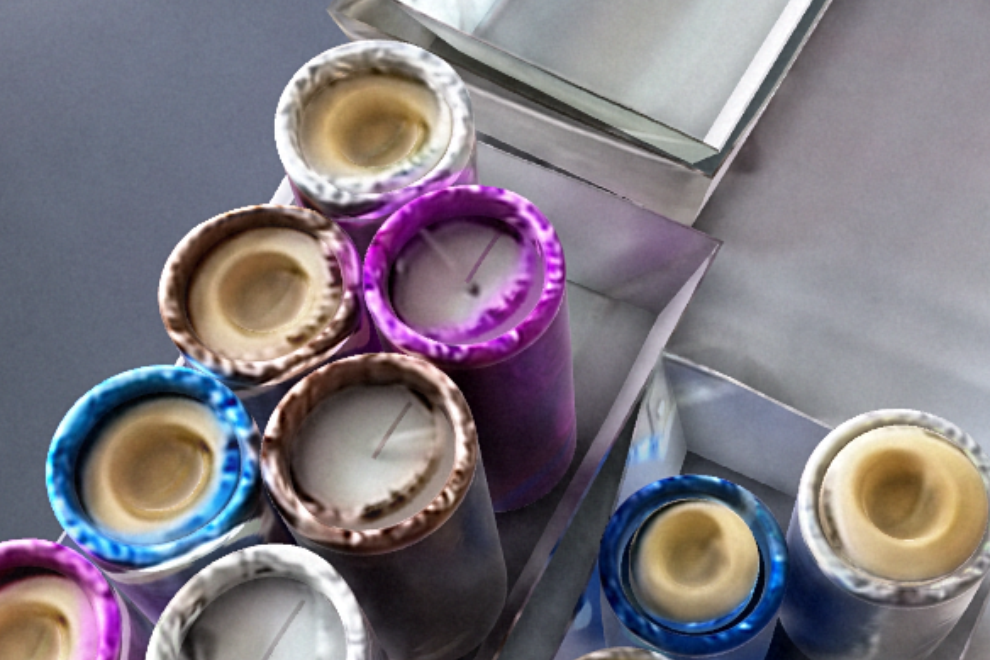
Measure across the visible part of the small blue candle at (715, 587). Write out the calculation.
Physical size ≈ 5.1 cm
Edge pixels: (603, 532), (777, 617)
Size in the image = √((777 - 603)² + (617 - 532)²) = 194 px
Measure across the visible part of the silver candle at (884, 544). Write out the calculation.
Physical size ≈ 5.1 cm
Edge pixels: (790, 520), (988, 571)
Size in the image = √((988 - 790)² + (571 - 520)²) = 204 px
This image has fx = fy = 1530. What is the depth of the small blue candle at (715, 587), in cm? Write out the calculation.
Distance = focal length × physical size / size in the image = 1530 × 5.1 / 194 = 40.2 cm
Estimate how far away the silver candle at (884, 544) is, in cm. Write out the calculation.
Distance = focal length × physical size / size in the image = 1530 × 5.1 / 204 = 38.2 cm
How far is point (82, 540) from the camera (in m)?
0.363
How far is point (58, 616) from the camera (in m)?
0.360
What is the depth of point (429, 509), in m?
0.361
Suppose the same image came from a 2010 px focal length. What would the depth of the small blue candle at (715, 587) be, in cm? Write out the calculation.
Distance = focal length × physical size / size in the image = 2010 × 5.1 / 194 = 52.8 cm
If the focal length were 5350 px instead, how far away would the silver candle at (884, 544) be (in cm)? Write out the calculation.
Distance = focal length × physical size / size in the image = 5350 × 5.1 / 204 = 133.7 cm
